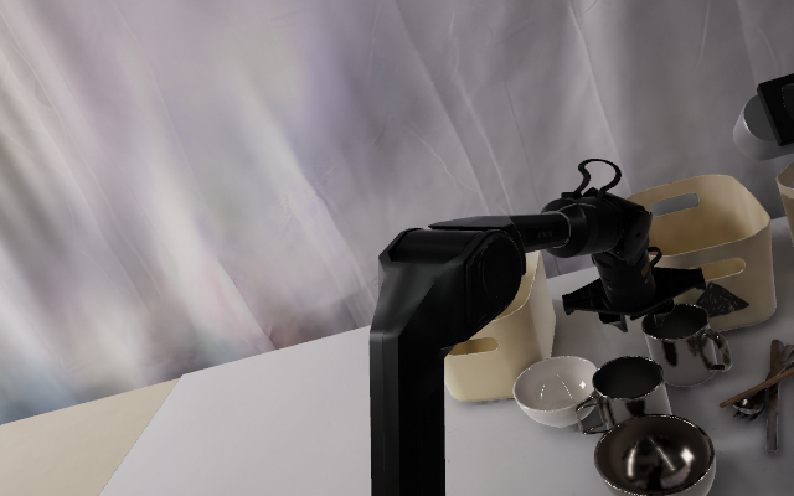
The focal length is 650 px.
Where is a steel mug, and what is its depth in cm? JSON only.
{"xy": [640, 378], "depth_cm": 82.9}
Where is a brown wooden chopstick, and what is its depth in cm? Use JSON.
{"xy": [772, 380], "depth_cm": 78.0}
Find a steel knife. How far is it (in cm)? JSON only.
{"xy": [771, 440], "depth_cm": 71.8}
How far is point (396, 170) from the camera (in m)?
1.245
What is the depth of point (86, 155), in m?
1.305
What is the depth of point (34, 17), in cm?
119.3
